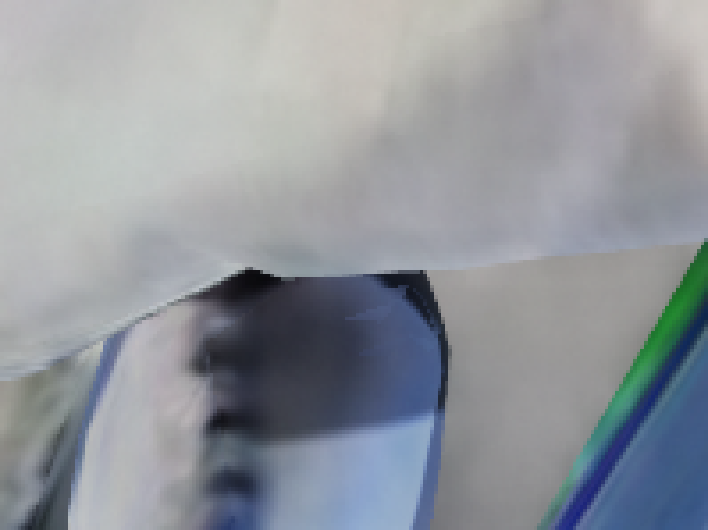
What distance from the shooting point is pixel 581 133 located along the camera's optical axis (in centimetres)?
37.2

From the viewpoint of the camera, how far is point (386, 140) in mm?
405

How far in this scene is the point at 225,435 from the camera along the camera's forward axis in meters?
0.578

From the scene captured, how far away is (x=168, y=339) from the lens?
61.8 cm

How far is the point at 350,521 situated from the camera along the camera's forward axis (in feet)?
1.943

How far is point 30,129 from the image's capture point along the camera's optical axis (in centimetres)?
48.2

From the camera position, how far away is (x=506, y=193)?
38.7cm

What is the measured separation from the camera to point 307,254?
43.3cm

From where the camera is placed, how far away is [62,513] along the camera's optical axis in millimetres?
767

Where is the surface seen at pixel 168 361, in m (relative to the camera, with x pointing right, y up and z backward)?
(-0.043, -0.022, -0.609)
